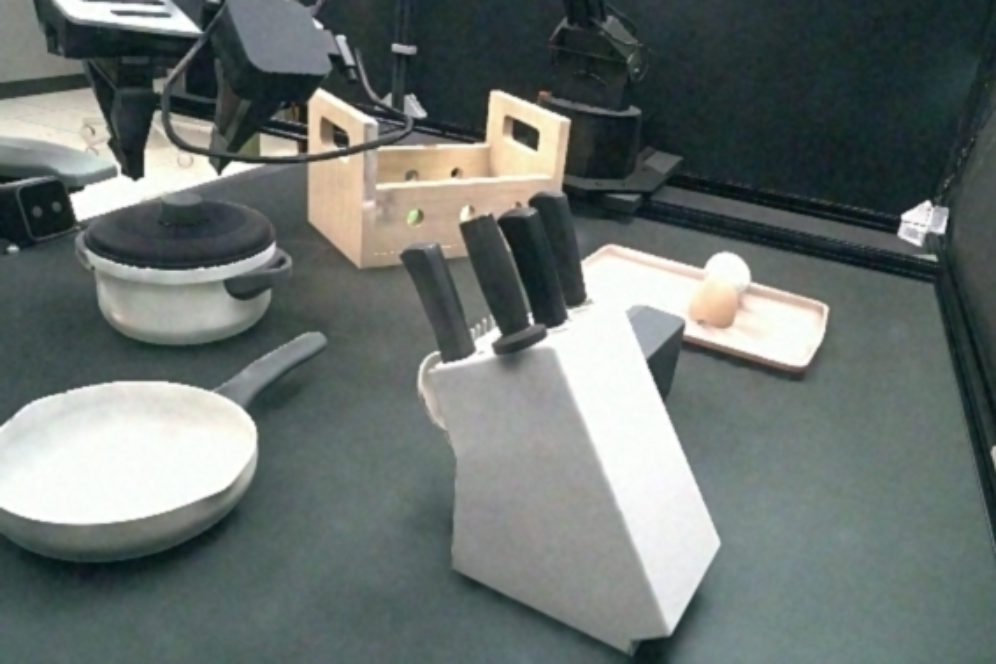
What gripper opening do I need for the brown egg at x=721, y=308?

0.039 m.

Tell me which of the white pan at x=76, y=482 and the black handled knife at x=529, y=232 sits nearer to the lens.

The black handled knife.

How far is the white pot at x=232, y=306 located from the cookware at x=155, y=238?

0.064 m.

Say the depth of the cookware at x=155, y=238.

0.519 m.

